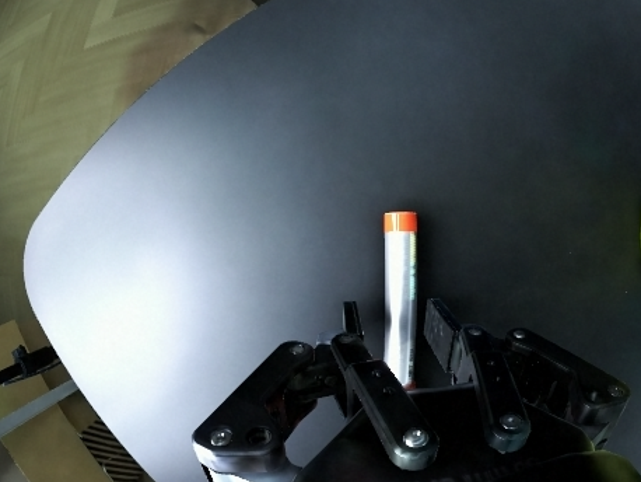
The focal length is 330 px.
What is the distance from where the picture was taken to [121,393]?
181mm

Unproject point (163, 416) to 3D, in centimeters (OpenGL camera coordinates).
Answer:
(-10.8, -11.8, -18.0)

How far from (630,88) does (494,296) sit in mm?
218

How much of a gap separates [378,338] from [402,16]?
0.641ft

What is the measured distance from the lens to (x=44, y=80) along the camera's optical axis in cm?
94.8

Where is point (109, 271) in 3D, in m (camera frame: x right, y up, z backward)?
(-0.136, -0.017, -0.179)

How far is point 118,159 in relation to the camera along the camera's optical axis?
0.177m

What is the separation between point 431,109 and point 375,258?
9.0 cm

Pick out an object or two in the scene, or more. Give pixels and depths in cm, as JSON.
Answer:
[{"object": "marker pen", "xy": [402, 292], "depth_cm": 15.4}]

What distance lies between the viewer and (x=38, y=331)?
899mm

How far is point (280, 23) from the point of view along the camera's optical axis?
17.0cm

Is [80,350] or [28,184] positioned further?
[28,184]

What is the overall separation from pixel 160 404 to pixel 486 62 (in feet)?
1.001

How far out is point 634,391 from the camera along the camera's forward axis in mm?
162

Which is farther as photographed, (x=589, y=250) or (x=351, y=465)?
(x=589, y=250)

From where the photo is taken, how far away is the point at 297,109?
0.560 ft

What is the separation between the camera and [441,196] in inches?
6.61

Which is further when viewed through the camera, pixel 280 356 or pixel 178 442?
pixel 178 442
